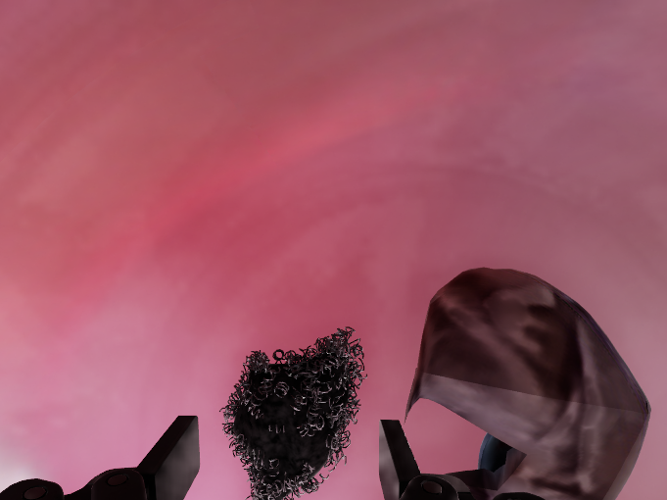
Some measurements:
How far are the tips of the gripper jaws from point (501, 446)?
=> 3.4 inches
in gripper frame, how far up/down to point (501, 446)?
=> 0.4 inches down
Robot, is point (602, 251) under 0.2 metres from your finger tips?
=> Yes
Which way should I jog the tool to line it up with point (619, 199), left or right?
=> Right
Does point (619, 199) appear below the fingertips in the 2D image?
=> No
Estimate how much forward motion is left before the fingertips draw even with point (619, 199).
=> 0.4 inches
